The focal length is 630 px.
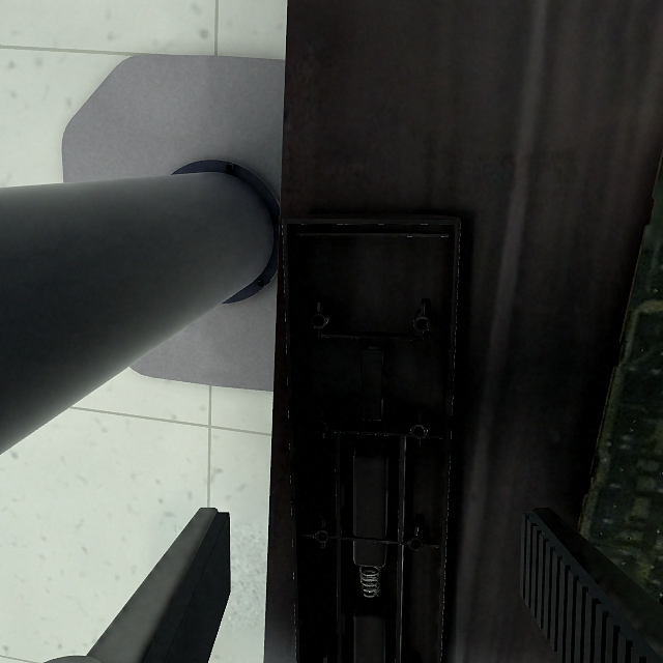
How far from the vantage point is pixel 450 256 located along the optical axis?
15.7 centimetres

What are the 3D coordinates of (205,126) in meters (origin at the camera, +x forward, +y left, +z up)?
(0.906, 0.181, 0.295)

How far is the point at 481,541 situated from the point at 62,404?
0.34m

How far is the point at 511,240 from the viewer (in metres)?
0.17

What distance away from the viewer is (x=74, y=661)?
0.08m

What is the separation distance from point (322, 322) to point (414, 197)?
4.1 cm

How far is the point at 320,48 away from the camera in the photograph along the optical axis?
0.527 ft

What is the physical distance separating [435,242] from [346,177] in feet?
0.10

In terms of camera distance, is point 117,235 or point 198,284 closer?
point 117,235

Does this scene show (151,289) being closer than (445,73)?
No

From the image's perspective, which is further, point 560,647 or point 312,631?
point 312,631

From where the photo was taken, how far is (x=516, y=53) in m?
0.15

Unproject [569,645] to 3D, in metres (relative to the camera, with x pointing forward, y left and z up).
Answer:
(0.119, -0.045, -0.060)

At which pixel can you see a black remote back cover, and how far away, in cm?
[375,530], 18.3 cm

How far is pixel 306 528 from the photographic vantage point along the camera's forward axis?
18.8cm

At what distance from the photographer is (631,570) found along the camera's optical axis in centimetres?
17.8

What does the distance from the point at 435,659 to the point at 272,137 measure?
0.81m

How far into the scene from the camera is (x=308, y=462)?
0.18 m
